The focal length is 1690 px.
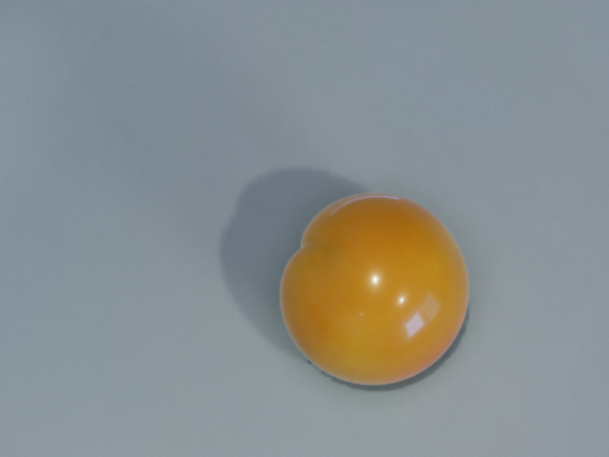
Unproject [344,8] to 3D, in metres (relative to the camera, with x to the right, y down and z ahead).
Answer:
(0.014, -0.078, 0.601)

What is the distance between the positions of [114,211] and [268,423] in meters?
0.09

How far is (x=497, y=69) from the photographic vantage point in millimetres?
595

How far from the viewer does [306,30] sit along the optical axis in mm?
598

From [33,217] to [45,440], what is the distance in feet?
0.25

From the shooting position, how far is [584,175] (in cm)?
58.3

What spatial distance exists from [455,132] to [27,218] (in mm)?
150

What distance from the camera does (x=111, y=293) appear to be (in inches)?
22.34

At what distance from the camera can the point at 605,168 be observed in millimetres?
584

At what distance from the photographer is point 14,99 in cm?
58.8

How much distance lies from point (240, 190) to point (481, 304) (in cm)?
9.1

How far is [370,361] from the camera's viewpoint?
1.713ft

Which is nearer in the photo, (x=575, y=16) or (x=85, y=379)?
(x=85, y=379)

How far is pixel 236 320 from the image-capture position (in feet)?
1.85

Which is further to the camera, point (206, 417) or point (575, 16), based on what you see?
point (575, 16)

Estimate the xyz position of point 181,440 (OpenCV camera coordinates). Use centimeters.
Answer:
(-4.0, 6.9, 55.3)

